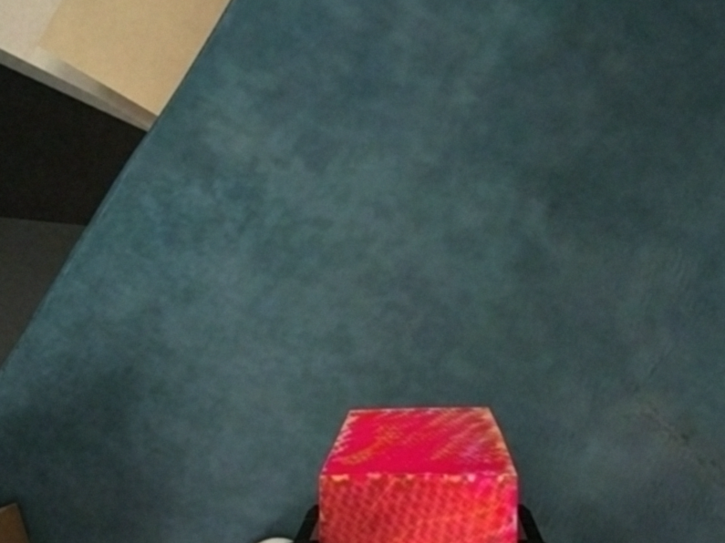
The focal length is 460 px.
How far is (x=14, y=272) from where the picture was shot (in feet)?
3.10

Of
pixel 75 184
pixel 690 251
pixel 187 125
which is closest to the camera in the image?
pixel 690 251

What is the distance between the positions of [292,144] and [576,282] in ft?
0.71

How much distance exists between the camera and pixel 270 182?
1.069 ft

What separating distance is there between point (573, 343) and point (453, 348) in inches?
3.19

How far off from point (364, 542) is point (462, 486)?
0.04m

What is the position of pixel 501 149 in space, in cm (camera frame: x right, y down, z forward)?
(9.7, -8.4, 30.2)

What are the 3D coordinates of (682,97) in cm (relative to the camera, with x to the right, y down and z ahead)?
(22.0, -11.9, 28.3)

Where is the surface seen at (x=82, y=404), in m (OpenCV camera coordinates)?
(-0.185, 0.088, 0.348)

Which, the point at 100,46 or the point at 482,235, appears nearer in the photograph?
the point at 482,235

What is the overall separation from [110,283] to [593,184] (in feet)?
1.11

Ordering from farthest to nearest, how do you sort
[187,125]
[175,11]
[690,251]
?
[175,11]
[187,125]
[690,251]

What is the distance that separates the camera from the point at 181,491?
340 mm

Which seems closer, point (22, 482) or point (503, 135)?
point (503, 135)

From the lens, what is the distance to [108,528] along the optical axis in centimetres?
34.8

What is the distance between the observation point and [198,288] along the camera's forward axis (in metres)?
0.34

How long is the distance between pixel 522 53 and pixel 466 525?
11.24 inches

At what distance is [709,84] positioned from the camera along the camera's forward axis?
0.921 ft

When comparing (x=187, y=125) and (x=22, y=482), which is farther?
(x=22, y=482)

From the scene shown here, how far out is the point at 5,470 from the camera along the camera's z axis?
35.7cm

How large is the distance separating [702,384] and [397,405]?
0.21 meters

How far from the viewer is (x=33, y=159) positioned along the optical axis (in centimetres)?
50.3

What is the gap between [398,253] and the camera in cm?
31.4
